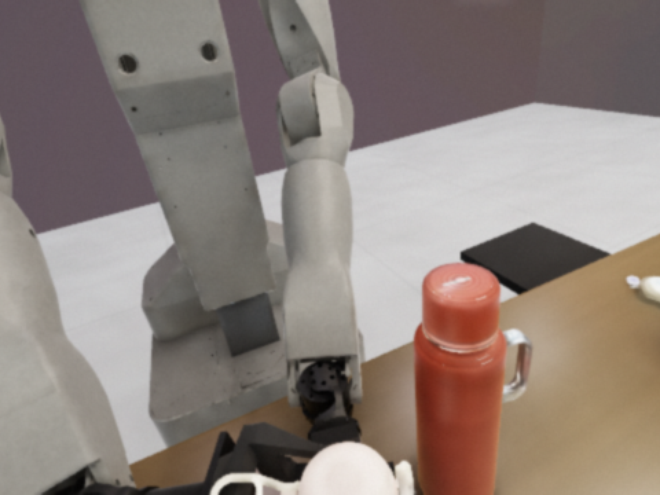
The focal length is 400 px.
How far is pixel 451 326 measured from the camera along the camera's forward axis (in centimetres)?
31.1

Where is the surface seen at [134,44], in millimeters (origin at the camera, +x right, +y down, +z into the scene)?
(-285, -296, 595)

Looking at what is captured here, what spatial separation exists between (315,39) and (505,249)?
68.5 centimetres

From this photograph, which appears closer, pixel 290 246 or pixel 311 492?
pixel 311 492

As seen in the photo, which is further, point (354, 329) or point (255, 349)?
point (255, 349)

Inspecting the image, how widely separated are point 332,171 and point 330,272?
0.151 m

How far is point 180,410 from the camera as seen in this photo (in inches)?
33.80

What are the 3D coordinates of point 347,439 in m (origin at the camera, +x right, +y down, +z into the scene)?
(0.015, 0.167, 0.351)

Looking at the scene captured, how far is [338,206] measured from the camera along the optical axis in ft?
1.826

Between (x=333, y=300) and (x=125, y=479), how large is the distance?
0.893 ft

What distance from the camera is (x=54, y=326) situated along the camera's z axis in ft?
1.191

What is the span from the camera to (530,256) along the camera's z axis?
3.179 feet

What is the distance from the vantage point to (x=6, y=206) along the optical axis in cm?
38.7

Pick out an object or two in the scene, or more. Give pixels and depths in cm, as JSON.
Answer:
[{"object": "red cup lid", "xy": [458, 301], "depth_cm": 30.2}, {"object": "red bottle", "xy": [444, 457], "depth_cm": 38.0}]

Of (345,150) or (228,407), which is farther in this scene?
(228,407)

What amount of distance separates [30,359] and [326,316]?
29.2 cm

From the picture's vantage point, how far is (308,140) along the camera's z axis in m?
0.592

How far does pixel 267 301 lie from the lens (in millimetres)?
954
